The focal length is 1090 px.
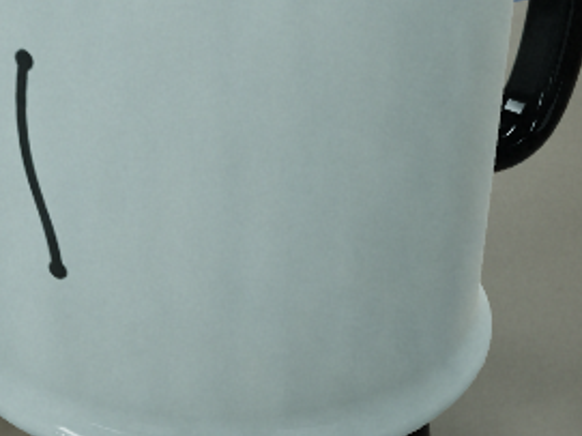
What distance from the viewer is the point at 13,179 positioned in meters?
0.135

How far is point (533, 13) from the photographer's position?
0.201 m

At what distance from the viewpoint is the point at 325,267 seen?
0.446ft

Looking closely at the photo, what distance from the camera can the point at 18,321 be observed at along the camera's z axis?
14.6cm

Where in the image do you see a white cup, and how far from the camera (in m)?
(142, 54), 0.121 m

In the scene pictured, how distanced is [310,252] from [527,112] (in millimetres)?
82

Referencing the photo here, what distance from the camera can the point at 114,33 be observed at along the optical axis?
0.395ft

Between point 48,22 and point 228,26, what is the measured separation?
21mm

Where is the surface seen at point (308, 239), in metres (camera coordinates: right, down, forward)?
(0.002, 0.003, 0.133)

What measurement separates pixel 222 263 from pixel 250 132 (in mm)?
17

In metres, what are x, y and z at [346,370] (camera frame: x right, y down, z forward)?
(0.007, 0.020, 0.145)

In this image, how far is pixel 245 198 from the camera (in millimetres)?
129

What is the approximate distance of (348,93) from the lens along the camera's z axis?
127 mm

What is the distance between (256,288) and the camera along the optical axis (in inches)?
5.30

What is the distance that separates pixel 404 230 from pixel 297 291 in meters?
0.016
